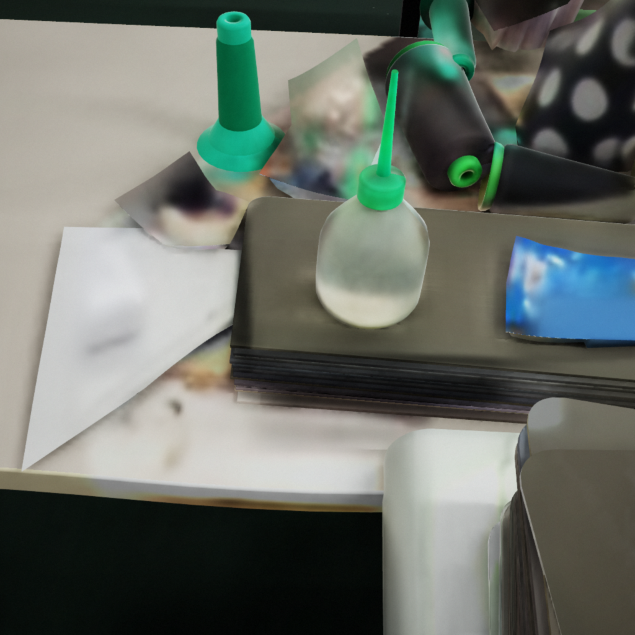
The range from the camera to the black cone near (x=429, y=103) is 59.0 centimeters.
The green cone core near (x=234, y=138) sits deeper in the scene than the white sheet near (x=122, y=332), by 12.9 centimeters.
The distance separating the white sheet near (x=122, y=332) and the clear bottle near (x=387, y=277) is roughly 17.2 centimeters.
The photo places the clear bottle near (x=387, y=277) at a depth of 43.8 centimeters.
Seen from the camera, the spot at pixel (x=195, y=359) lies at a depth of 48.6 centimeters.
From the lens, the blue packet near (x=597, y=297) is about 47.7 centimeters away.
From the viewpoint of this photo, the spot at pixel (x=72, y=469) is 43.1 centimeters away.
